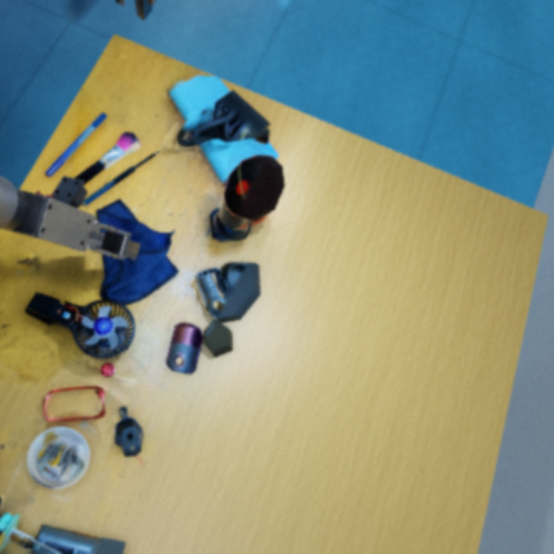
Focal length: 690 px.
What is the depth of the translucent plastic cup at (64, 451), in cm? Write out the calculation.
Physical size ≈ 6.9 cm
Edge pixels: (36, 480), (81, 435)
Size in pixels = √((81 − 36)² + (480 − 435)²) = 64 px
Depth = focal length × physical size ÷ size in pixels = 690 × 6.9 ÷ 64 = 74.4 cm
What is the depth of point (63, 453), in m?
0.814
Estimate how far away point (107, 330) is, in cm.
84.1
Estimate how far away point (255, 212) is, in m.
0.873
